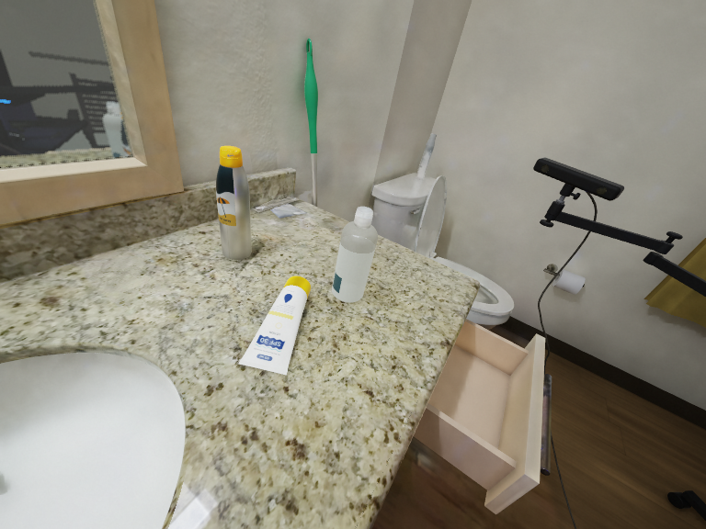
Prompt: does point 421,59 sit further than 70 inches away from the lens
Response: no

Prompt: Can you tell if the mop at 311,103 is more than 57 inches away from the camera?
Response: no

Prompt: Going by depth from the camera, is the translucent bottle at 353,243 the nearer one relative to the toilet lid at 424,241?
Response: yes

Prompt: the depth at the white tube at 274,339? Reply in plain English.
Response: About 14.7 inches from the camera.

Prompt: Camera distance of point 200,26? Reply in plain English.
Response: 18.4 inches from the camera.

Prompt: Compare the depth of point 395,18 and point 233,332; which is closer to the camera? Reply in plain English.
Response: Closer: point 233,332

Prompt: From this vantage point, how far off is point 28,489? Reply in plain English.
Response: I'd say 13.0 inches.

